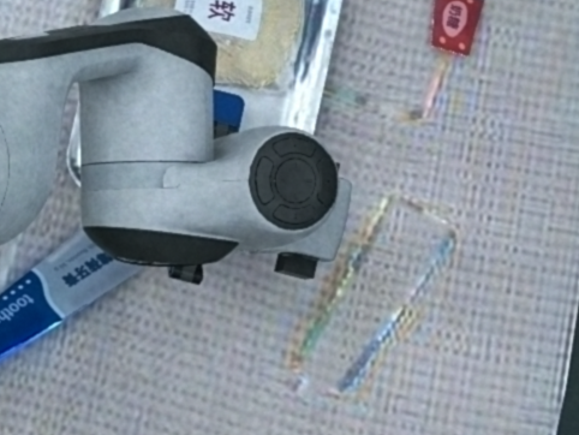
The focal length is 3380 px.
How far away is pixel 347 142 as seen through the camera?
277.9 centimetres

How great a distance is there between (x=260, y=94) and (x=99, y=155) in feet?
1.286

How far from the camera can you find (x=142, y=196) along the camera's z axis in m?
2.373

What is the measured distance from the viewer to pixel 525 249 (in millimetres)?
2772

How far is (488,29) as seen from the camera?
282.6 centimetres

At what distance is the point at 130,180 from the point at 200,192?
0.164ft

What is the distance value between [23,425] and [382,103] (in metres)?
0.404

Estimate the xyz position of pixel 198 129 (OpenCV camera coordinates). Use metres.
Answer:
(-0.064, -0.063, 2.394)

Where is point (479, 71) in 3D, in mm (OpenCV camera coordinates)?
(159, -122, 2814)

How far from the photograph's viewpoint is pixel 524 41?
2.827 metres

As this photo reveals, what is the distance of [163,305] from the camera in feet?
8.912

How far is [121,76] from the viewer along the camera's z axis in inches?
93.43

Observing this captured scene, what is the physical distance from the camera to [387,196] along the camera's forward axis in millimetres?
2770

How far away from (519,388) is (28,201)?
0.664 m
